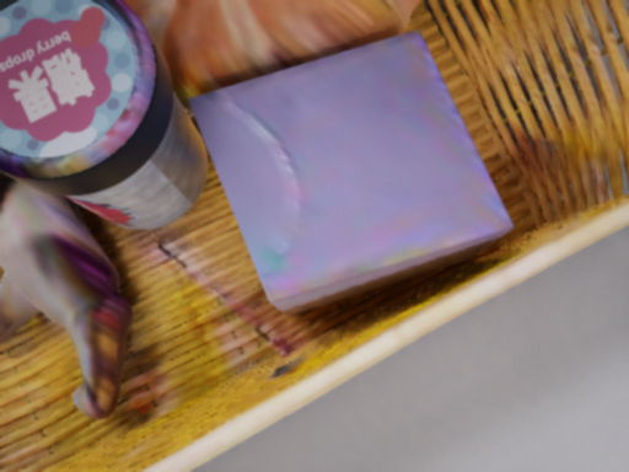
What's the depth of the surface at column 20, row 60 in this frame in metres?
The surface at column 20, row 60 is at a depth of 0.153 m.
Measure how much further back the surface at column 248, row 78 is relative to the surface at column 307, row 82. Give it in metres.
The depth gap between the surface at column 307, row 82 and the farther surface at column 248, row 78 is 0.029 m.
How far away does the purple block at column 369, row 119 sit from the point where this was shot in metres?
Measured from the camera, the purple block at column 369, row 119 is 0.173 m away.
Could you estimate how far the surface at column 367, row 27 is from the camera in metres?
The surface at column 367, row 27 has a depth from the camera of 0.198 m.
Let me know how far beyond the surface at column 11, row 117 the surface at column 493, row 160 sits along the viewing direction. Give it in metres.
The camera's distance to the surface at column 493, row 160 is greater than its distance to the surface at column 11, row 117 by 0.080 m.
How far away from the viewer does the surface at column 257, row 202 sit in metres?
From where the picture was taken, the surface at column 257, row 202 is about 0.171 m away.
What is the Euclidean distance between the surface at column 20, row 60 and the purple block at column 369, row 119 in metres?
Measured point to point, the surface at column 20, row 60 and the purple block at column 369, row 119 are 0.085 m apart.
